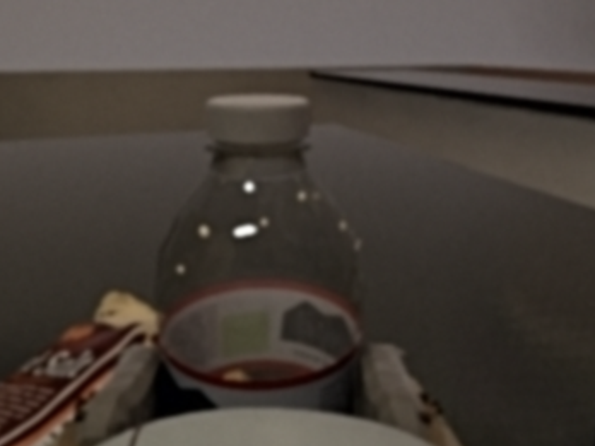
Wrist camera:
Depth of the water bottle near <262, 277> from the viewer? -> 5.5 inches.
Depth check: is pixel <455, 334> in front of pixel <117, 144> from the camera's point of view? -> yes
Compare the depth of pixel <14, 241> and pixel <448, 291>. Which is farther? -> My answer is pixel <14, 241>.
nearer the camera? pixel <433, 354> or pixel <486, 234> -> Pixel <433, 354> is nearer the lens.
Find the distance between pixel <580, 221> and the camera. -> It's roughly 32.5 inches from the lens.
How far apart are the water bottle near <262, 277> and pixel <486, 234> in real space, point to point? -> roughly 26.6 inches
